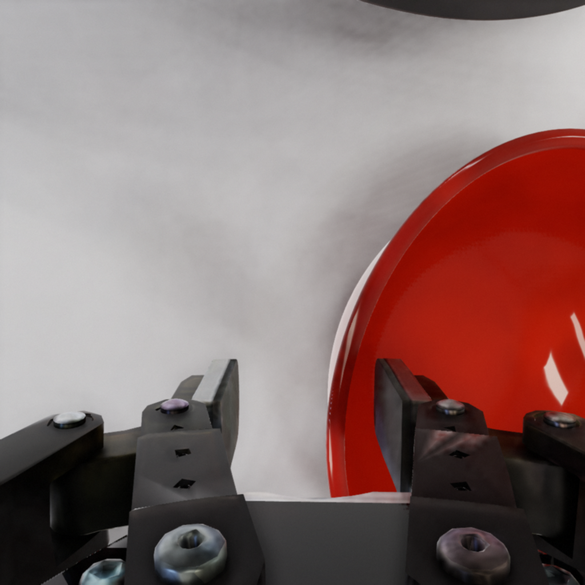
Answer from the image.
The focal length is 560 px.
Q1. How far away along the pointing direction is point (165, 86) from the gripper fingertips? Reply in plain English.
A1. Something like 1.0 inches.

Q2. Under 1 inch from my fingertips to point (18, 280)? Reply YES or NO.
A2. NO

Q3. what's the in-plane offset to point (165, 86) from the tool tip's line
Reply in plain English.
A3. Move the gripper 1.6 inches left and 3.4 inches up.

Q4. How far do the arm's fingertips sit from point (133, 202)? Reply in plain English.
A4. Roughly 3.0 inches.

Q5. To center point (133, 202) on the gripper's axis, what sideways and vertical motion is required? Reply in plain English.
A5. The in-plane displacement from the gripper axis to point (133, 202) amounts to 2.0 inches left and 2.0 inches up.

